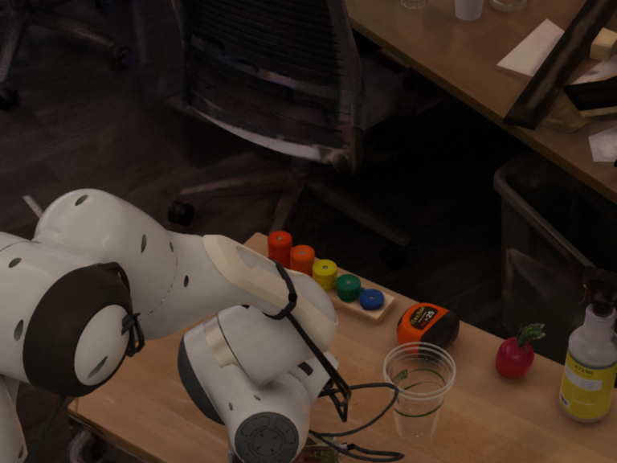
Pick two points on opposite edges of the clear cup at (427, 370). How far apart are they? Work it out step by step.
True size ~ 9.3 cm
Endpoints: (384, 370), (456, 370)
Apparent size = 456 - 384 = 72 px
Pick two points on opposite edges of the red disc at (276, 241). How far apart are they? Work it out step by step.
True size ~ 3.6 cm
Endpoints: (267, 241), (291, 241)
Apparent size = 291 - 267 = 24 px
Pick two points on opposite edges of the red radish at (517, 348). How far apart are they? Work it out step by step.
True size ~ 4.5 cm
Endpoints: (503, 342), (534, 355)
Apparent size = sqrt((534 - 503)**2 + (355 - 342)**2) = 34 px
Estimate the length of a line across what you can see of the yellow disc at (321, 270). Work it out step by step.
True size ~ 3.7 cm
Endpoints: (312, 270), (337, 270)
Apparent size = 337 - 312 = 25 px
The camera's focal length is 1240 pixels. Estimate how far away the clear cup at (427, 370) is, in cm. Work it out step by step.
Distance from the camera = focal length * true size / apparent size = 1240 * 9.3 / 72 = 160.2 cm
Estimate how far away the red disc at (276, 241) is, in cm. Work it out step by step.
Distance from the camera = focal length * true size / apparent size = 1240 * 3.6 / 24 = 186.0 cm
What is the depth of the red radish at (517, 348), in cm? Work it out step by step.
Distance from the camera = focal length * true size / apparent size = 1240 * 4.5 / 34 = 164.1 cm
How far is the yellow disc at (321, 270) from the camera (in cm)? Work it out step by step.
Distance from the camera = focal length * true size / apparent size = 1240 * 3.7 / 25 = 183.5 cm
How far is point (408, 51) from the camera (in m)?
2.74
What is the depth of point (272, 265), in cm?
130.2
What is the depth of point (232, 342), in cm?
134.1
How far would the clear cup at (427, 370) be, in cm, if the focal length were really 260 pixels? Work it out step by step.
Distance from the camera = focal length * true size / apparent size = 260 * 9.3 / 72 = 33.6 cm
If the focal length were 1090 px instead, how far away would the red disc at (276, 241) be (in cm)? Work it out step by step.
Distance from the camera = focal length * true size / apparent size = 1090 * 3.6 / 24 = 163.5 cm
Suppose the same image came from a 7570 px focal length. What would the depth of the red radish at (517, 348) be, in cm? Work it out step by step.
Distance from the camera = focal length * true size / apparent size = 7570 * 4.5 / 34 = 1001.9 cm
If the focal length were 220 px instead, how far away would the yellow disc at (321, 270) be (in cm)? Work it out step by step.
Distance from the camera = focal length * true size / apparent size = 220 * 3.7 / 25 = 32.6 cm
